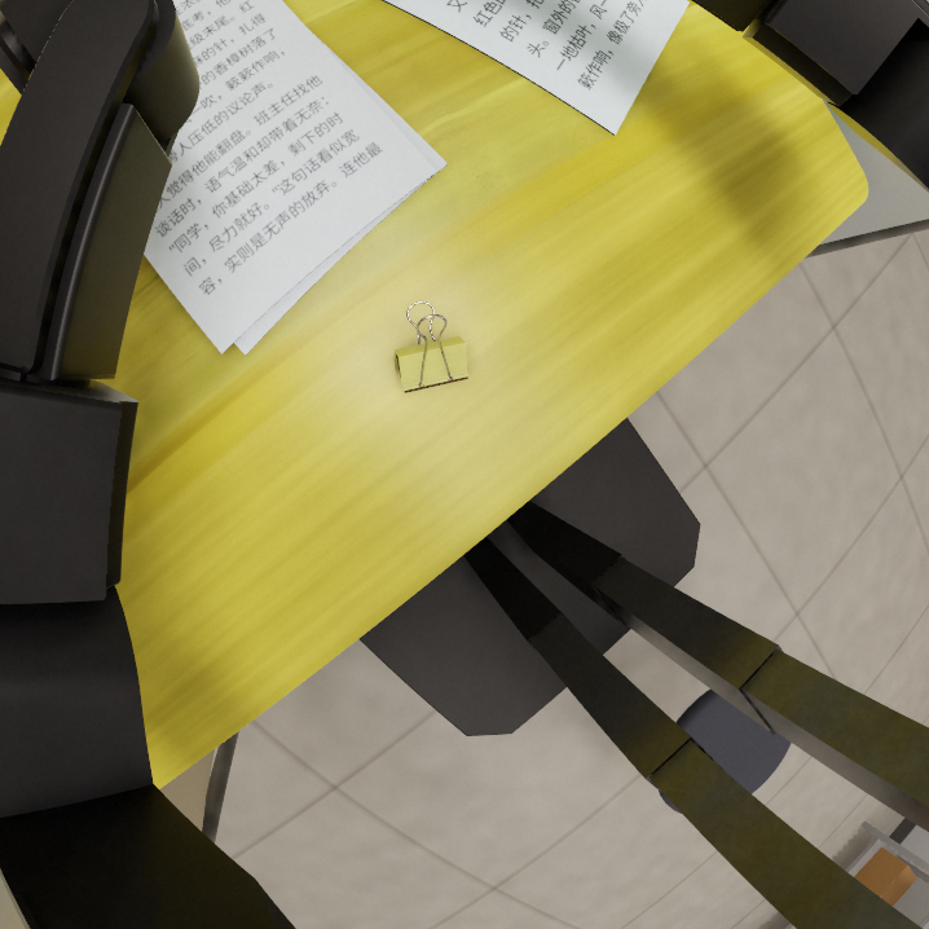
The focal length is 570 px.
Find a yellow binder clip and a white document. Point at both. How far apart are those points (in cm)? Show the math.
Yellow binder clip: at (414, 361), depth ≈ 39.2 cm
White document: at (264, 324), depth ≈ 37.0 cm
Difference in the image plane ≈ 11.0 cm
Depth difference = 39.2 − 37.0 = 2.2 cm
Distance = √(difference in the image plane² + depth difference²) = √(11.0² + 2.2²) = 11.2 cm
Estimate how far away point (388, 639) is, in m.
0.883
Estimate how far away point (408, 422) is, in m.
0.408
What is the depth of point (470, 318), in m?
0.421
